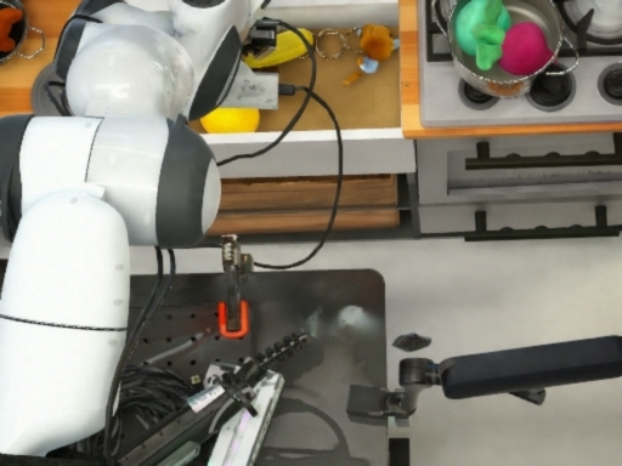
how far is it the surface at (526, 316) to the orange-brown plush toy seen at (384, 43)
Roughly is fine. 0.6 meters.
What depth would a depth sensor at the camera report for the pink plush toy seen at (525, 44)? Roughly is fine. 2.4 meters.
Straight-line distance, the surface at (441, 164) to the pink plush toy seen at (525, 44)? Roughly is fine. 0.3 meters.
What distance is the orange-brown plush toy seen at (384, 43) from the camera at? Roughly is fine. 2.6 meters.
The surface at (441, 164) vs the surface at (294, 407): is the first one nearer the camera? No.
